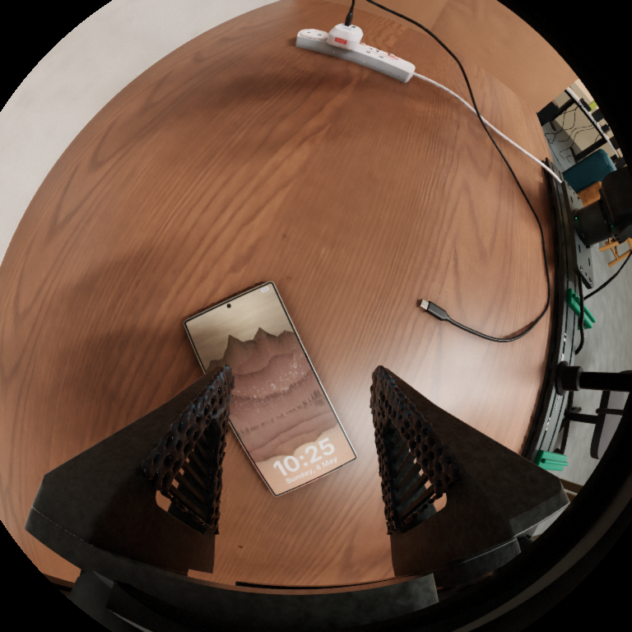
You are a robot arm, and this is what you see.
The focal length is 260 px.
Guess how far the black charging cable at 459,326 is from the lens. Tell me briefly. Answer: Close to 22.7 cm.
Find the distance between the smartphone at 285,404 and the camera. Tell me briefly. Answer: 18.7 cm, roughly.
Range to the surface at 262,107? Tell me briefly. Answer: Around 23.4 cm.
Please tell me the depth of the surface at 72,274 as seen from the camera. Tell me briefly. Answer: About 17.7 cm from the camera.
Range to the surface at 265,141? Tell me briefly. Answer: Roughly 22.7 cm from the viewpoint.
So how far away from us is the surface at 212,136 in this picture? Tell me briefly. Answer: It's roughly 21.9 cm from the lens.
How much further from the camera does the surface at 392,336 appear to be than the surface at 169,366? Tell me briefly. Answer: 3.3 cm farther.
